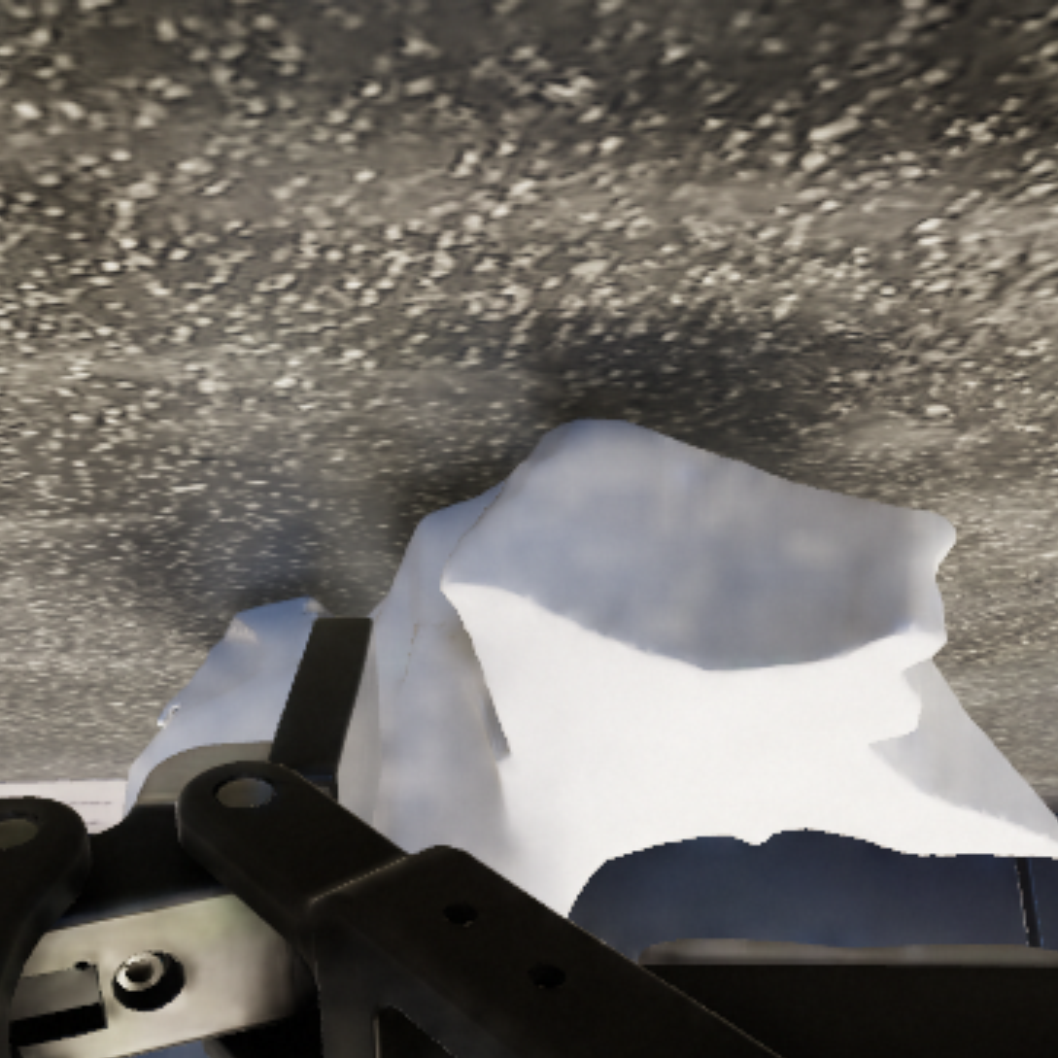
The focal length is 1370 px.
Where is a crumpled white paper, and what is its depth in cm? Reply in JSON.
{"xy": [657, 584], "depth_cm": 18.8}
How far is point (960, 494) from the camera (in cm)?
28.3
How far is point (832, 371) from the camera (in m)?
0.226
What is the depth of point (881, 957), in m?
0.102
